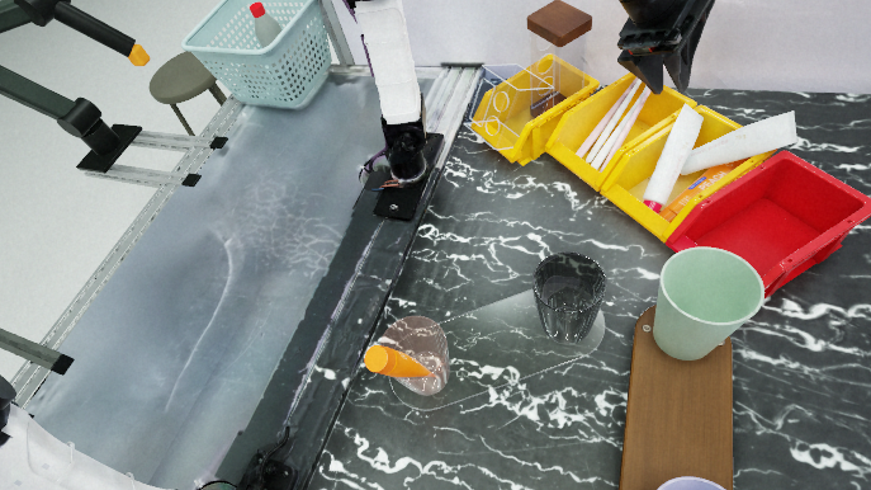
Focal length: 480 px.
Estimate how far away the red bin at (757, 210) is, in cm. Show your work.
Real span: about 14.2 cm
Edge pixels: (741, 176), (803, 271)
Span in pixels = sqrt((803 - 741)^2 + (271 - 176)^2) = 113 px
Distance from the camera = focal length * real span / span in pixels = 480 * 14.2 / 113 = 60.3 cm
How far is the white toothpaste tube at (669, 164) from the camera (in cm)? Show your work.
Real span: about 14.3 cm
Edge pixels: (654, 201), (694, 110)
Span in pixels = sqrt((694 - 654)^2 + (201 - 110)^2) = 99 px
Distance from the camera = focal length * real span / span in pixels = 480 * 14.3 / 99 = 69.3 cm
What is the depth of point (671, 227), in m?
0.633
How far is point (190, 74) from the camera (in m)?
1.898
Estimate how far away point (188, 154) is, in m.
1.093
